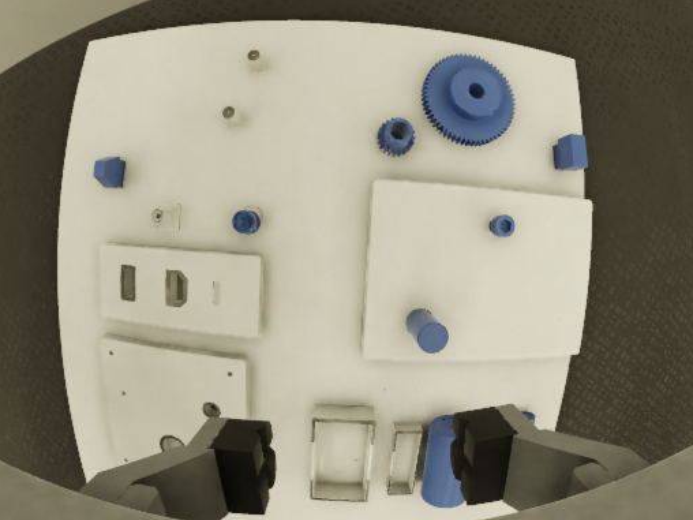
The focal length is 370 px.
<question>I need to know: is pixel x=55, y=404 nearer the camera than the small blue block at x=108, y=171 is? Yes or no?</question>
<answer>No</answer>
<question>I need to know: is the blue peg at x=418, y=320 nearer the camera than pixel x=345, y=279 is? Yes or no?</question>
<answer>Yes</answer>
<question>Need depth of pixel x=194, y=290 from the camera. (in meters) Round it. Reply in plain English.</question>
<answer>The range from the camera to pixel x=194, y=290 is 0.22 metres.</answer>
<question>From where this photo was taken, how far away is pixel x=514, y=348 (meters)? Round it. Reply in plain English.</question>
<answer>The camera is separated from pixel x=514, y=348 by 0.22 metres.</answer>
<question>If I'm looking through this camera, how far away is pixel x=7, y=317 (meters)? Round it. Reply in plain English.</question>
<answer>Pixel x=7, y=317 sits 0.23 metres from the camera.</answer>
